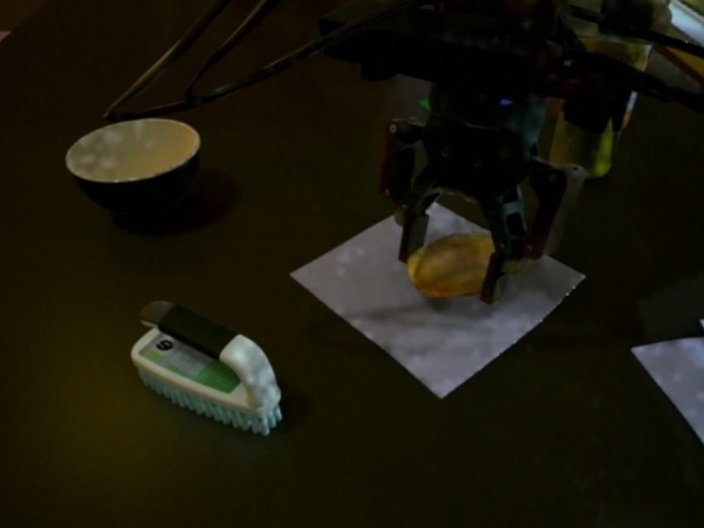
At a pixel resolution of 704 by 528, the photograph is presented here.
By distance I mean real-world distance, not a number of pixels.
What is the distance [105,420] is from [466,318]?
25.4 centimetres

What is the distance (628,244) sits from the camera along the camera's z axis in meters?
0.51

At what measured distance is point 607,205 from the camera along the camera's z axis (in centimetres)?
55.4

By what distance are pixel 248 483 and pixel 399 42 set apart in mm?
254

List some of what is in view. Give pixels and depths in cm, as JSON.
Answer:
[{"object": "white scrub brush", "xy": [206, 361], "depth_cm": 37.1}, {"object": "bowl", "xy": [139, 153], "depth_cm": 57.1}]

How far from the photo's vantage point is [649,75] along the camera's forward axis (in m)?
0.24

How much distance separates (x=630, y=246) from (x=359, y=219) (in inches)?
9.06

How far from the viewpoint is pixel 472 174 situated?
395 millimetres

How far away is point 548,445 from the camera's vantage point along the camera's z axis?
1.173 ft

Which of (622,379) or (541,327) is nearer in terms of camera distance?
(622,379)

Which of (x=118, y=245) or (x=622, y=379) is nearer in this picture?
(x=622, y=379)

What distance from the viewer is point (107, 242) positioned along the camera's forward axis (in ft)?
1.70

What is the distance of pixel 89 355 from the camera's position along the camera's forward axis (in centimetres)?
41.4

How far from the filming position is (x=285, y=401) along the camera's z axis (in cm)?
38.3

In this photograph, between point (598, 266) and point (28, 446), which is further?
point (598, 266)

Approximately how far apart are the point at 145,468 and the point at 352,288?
19.7 centimetres

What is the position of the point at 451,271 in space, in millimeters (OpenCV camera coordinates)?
(71, 6, 429)

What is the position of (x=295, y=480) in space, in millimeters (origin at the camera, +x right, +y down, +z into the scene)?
(-33, 124, 339)
